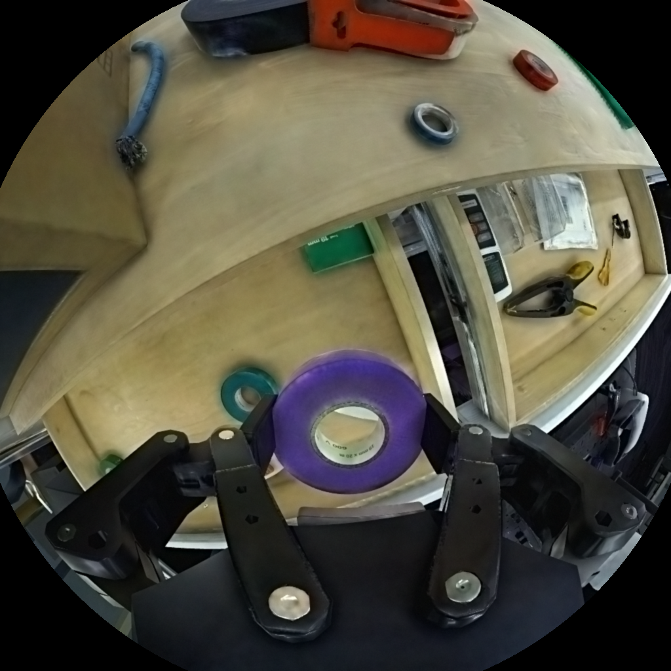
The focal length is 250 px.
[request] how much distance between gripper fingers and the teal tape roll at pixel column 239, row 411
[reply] About 22.2 centimetres
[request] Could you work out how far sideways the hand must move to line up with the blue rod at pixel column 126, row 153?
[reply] Left 15.9 centimetres
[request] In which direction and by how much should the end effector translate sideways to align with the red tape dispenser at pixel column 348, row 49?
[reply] Right 0.4 centimetres
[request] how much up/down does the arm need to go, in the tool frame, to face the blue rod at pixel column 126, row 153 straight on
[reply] Up 17.1 centimetres
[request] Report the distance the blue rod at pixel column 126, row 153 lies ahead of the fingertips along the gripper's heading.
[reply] About 1.0 centimetres
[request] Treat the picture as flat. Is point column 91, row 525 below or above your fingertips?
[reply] Below
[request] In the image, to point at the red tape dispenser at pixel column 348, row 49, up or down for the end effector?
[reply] Up
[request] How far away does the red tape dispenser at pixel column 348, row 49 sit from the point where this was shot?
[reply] About 10.5 centimetres
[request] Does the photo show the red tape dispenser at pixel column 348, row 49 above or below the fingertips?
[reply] Above
